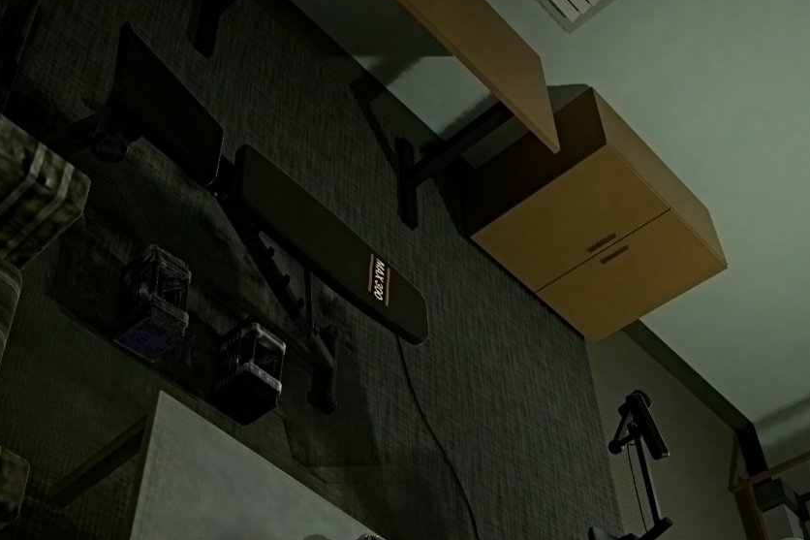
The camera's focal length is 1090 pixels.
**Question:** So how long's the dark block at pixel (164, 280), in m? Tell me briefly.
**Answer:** Best guess, 0.33 meters.

